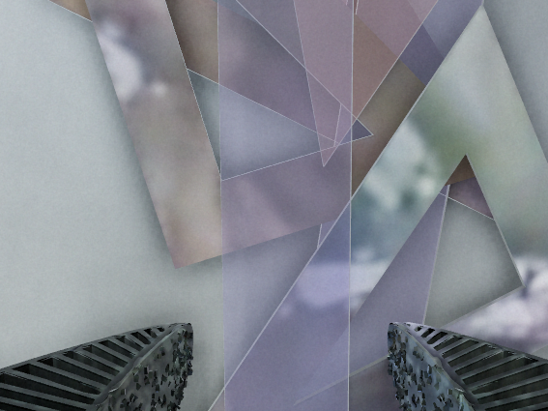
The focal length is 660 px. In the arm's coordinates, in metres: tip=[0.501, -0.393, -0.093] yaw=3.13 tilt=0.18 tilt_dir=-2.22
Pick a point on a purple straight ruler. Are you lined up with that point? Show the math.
Purple straight ruler: at (306, 181)
Going straight down, the gripper lands at: (289, 339)
Offset right in the image: about 0.004 m
Offset up in the image: about 0.036 m
Image right, in the arm's axes = (cos(yaw), sin(yaw)) = (cos(3.13), sin(3.13)) = (-1.000, 0.012)
Image up, in the arm's axes = (-sin(yaw), cos(yaw)) = (-0.012, -1.000)
Move = offset right * image right + offset up * image up = 0.004 * (-1.000, 0.012) + 0.036 * (-0.012, -1.000) = (-0.004, -0.036) m
Target = tip + move = (0.501, -0.393) + (-0.004, -0.036) = (0.497, -0.429) m
Distance to move = sqrt((-0.004)^2 + (-0.036)^2) = 0.036 m
Lined up (within 0.02 m)? 0.036 >= 0.02, so no
